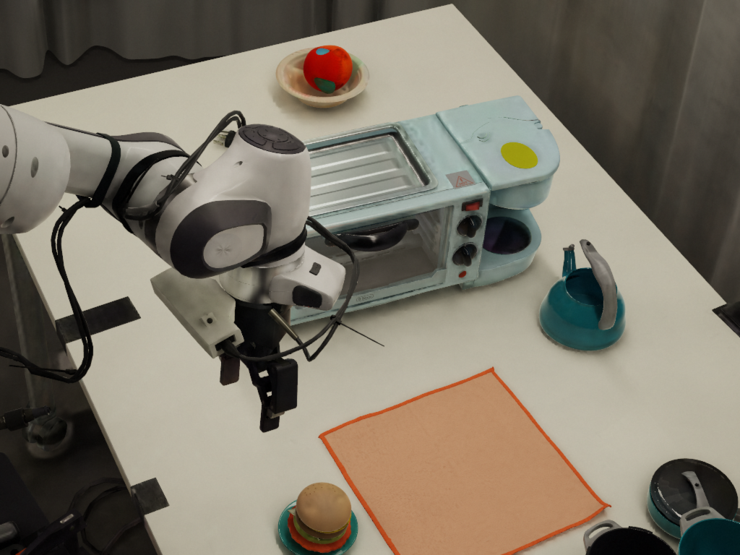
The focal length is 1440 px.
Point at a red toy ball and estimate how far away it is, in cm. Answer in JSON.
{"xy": [332, 71], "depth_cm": 240.7}
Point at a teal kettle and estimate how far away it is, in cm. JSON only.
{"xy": [594, 309], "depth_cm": 201.3}
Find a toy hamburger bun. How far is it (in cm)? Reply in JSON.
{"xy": [316, 499], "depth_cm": 173.9}
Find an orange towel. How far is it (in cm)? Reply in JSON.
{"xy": [423, 492], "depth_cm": 184.6}
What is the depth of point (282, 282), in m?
1.48
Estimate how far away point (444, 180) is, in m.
1.99
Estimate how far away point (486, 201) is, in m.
1.99
